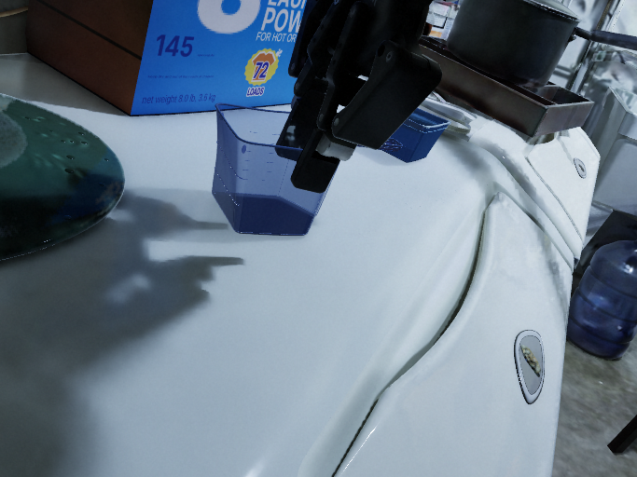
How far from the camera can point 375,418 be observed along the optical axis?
0.974ft

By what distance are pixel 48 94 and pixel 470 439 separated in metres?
0.412

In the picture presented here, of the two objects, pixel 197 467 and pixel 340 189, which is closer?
pixel 197 467

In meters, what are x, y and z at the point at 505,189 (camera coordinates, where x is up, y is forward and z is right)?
(0.057, 0.691, 0.216)

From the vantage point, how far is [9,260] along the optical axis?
0.301 metres

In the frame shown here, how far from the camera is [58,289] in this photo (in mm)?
292

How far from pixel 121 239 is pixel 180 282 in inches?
1.87

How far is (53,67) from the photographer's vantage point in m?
0.553

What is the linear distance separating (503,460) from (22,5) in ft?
1.825

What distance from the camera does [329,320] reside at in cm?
33.2

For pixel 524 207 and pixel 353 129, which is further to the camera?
pixel 524 207

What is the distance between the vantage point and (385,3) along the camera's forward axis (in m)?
0.292

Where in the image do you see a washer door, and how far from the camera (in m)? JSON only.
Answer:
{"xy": [450, 461], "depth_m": 0.319}

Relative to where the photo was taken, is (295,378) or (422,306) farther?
(422,306)

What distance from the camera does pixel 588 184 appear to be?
102.5cm

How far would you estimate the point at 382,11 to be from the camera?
0.960 feet

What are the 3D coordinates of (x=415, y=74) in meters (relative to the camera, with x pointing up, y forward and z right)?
(0.076, 0.275, 0.045)

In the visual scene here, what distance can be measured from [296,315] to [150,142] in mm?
220

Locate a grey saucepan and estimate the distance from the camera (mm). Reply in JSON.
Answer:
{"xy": [491, 18], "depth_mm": 908}
